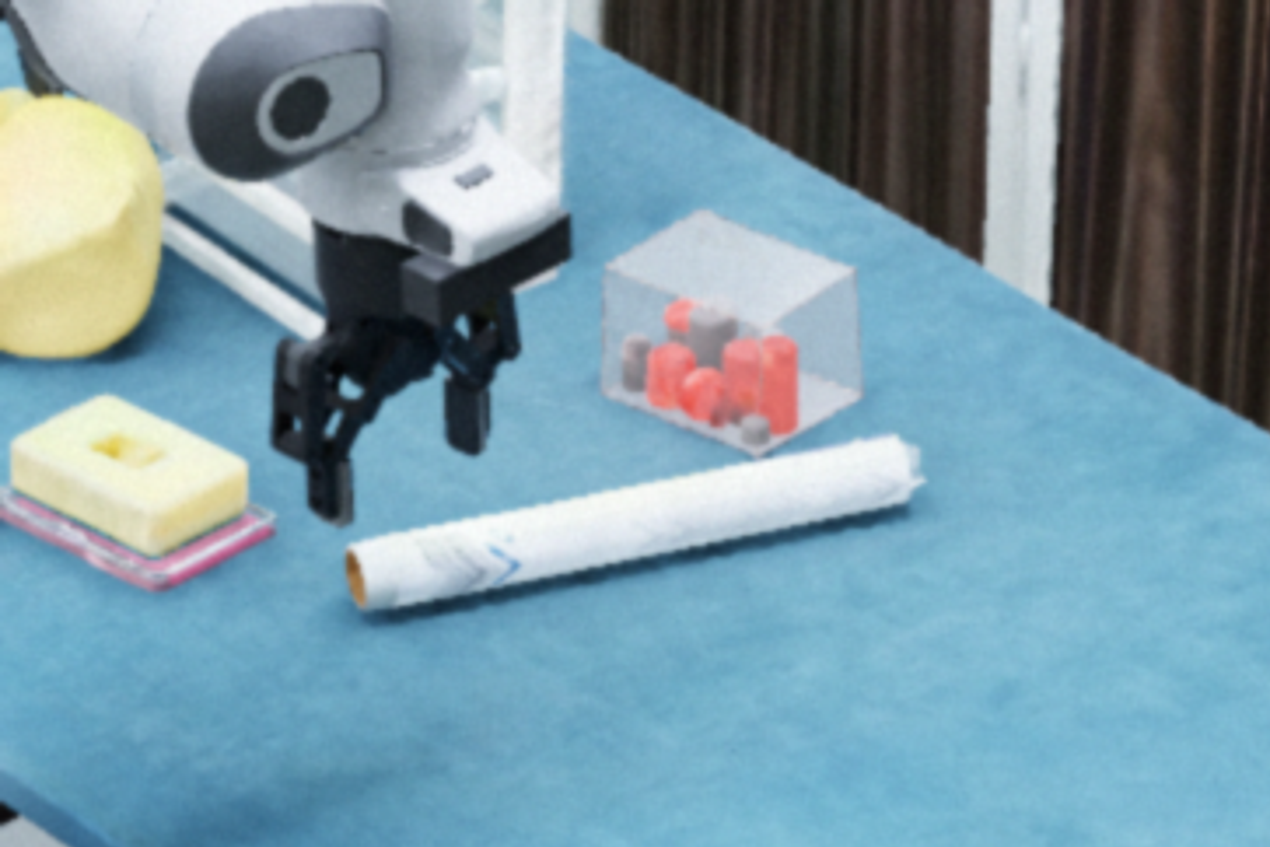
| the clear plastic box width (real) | 0.15 metres |
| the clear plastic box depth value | 4.55 metres |
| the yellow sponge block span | 0.12 metres |
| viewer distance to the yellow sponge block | 4.49 metres |
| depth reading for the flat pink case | 4.49 metres |
